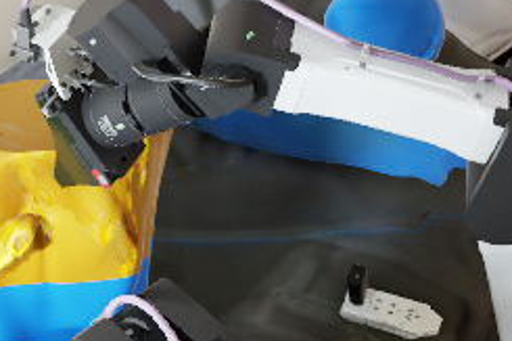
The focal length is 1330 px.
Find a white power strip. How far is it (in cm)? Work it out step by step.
Location: (393, 321)
Edges: (344, 300), (438, 327)
Size in the image = √((438 - 344)² + (327 - 300)²) = 98 px
Actual size ≈ 11.9 cm
Distance from the camera = focal length × actual size / size in the image = 1330 × 11.9 / 98 = 161.5 cm
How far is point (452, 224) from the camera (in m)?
1.772
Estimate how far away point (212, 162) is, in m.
1.804
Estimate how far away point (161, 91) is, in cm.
107.9
